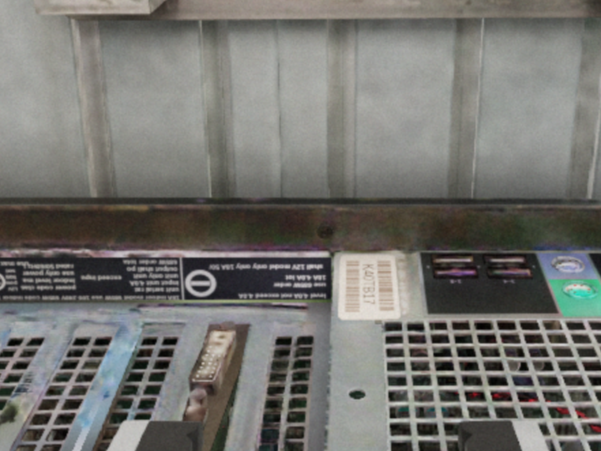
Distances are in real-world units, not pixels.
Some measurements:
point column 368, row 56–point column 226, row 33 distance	4.8 cm
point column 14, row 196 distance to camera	30.1 cm
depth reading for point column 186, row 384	25.1 cm
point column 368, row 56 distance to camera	27.3 cm
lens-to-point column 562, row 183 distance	28.7 cm
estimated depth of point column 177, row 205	27.7 cm
